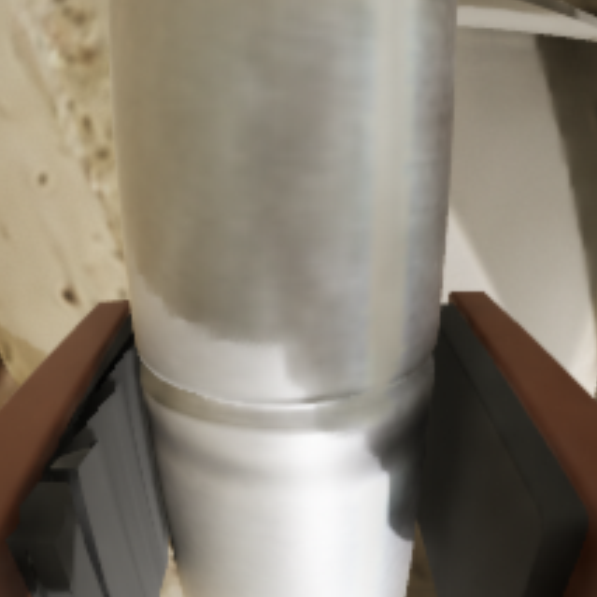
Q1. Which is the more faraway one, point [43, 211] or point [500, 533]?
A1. point [43, 211]

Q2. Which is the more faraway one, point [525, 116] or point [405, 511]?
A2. point [525, 116]

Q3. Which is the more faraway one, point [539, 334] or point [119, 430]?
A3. point [539, 334]

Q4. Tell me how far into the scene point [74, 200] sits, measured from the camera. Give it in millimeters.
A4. 182

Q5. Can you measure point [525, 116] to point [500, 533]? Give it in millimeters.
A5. 117

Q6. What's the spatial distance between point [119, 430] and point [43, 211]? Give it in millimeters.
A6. 162

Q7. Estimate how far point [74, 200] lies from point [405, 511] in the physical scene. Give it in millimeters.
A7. 163

